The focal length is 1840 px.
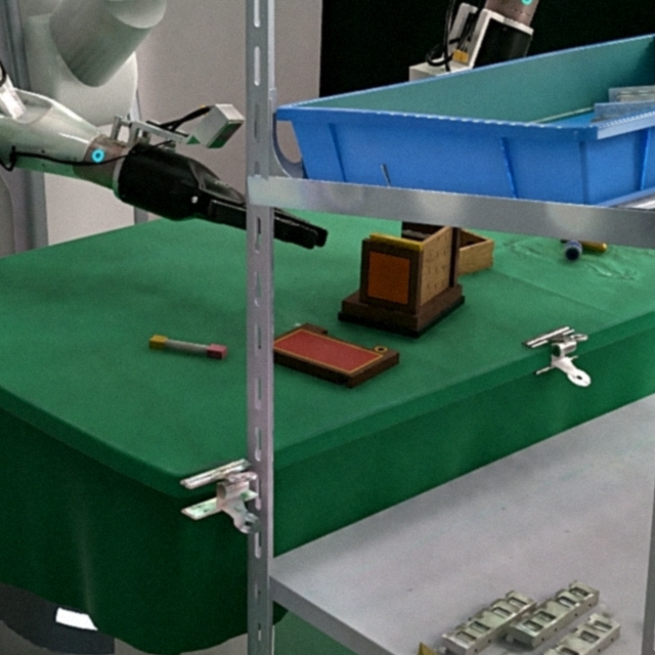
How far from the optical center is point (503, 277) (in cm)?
222.5

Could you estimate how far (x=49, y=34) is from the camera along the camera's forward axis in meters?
2.573

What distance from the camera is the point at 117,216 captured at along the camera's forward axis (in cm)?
273.7

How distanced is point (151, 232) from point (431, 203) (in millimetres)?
902

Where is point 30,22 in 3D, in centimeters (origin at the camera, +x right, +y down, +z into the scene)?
(-41.7, -42.8, 257.9)

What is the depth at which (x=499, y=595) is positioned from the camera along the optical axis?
1761mm

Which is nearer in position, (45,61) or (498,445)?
(498,445)

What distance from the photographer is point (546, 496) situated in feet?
6.391

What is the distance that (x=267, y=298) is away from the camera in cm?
166.1

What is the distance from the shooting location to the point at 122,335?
6.606ft

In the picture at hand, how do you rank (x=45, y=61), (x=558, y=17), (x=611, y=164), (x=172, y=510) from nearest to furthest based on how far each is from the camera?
(x=611, y=164), (x=172, y=510), (x=45, y=61), (x=558, y=17)

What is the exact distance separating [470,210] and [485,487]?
1.899ft

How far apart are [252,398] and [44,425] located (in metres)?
0.244

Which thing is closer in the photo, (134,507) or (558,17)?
(134,507)

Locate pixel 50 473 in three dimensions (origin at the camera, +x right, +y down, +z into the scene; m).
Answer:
(-0.279, 0.147, 1.860)

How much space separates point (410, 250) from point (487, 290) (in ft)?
0.682

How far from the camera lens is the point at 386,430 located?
1.883 m
